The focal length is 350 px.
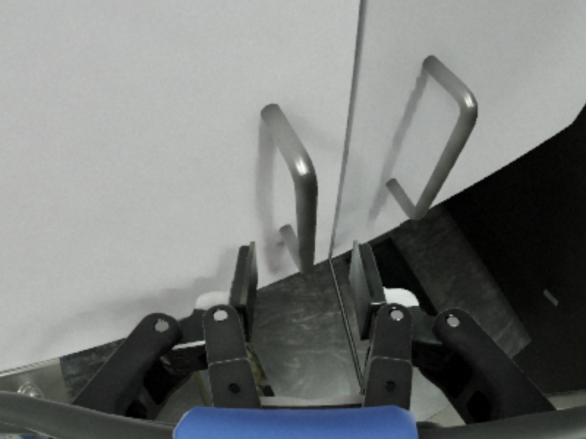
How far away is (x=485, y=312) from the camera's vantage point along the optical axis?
698 millimetres

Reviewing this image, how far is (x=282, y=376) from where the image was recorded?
66.6 centimetres

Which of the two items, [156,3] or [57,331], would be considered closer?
[156,3]

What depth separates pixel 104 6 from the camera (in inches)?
2.47

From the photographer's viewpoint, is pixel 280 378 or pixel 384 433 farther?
pixel 280 378

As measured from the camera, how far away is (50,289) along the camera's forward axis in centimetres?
15.5

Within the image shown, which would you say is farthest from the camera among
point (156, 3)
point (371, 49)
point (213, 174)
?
point (213, 174)

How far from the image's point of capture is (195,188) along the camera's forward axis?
5.45 inches

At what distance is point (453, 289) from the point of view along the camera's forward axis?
2.396 feet

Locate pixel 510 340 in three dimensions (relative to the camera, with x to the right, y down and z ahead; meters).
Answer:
(0.496, 0.297, 0.661)

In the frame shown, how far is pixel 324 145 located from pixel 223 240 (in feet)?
0.254

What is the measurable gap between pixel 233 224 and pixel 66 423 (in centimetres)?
14.5

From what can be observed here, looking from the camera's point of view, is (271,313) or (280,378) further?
(271,313)

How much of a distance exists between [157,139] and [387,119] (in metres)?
0.105

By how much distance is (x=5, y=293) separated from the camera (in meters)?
0.140

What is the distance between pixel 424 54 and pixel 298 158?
76mm

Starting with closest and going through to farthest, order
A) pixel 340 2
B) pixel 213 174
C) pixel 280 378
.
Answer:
pixel 340 2
pixel 213 174
pixel 280 378

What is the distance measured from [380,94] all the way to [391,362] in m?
0.106

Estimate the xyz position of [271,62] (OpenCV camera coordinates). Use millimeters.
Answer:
(-7, -49, 101)

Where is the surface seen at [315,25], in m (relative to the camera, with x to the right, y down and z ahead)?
(0.007, -0.060, 0.095)

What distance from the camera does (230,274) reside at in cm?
23.2

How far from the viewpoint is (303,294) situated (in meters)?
0.746

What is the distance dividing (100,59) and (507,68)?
0.207m
